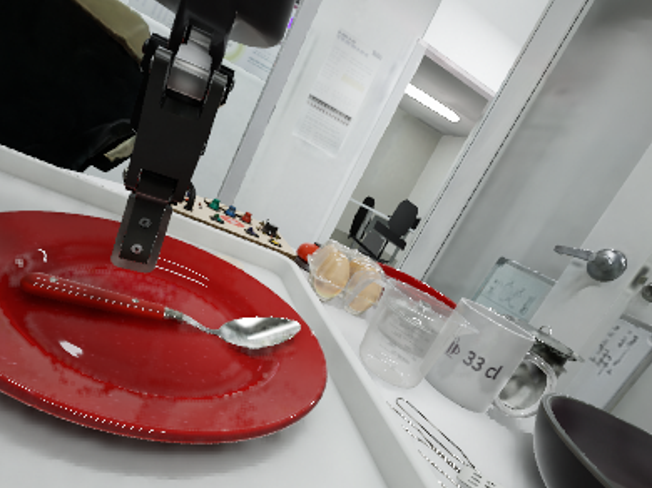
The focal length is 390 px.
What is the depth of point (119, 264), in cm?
19.4
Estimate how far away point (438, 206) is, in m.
1.76
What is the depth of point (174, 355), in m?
0.25
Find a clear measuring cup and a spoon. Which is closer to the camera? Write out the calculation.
Clear measuring cup: pixel (417, 335), depth ≈ 34.5 cm
Spoon: pixel (246, 335), depth ≈ 30.8 cm
Compare the depths: 30.8 < 34.5
Answer: spoon
